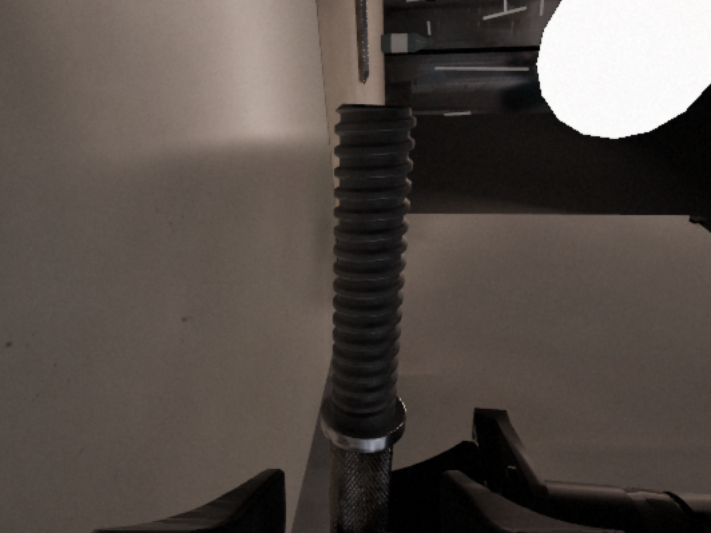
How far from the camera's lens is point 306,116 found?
67.6 centimetres

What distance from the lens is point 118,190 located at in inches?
10.04

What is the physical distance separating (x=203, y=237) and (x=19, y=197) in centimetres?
16.5

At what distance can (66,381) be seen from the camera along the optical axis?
218 millimetres

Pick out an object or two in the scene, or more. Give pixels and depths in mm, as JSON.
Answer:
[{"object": "long thin grey slab", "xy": [362, 3], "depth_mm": 1265}, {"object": "dumbbell bar", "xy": [358, 448], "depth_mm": 155}]

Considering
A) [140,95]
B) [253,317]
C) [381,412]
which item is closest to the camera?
[381,412]

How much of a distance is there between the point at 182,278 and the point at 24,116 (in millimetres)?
149

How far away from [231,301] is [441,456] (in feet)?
0.86

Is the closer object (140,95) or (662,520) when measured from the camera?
(662,520)

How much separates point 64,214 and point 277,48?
0.40 metres

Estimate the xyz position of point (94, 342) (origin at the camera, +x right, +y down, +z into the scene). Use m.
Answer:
(-0.138, 0.041, 0.236)

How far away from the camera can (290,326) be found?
23.81 inches

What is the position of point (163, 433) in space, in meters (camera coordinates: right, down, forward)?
(-0.131, 0.115, 0.301)

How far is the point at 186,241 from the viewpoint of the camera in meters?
0.33

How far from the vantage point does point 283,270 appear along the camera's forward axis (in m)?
0.57

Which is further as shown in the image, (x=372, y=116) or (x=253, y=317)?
(x=253, y=317)

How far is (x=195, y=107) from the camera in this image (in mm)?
341

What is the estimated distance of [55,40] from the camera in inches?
8.33
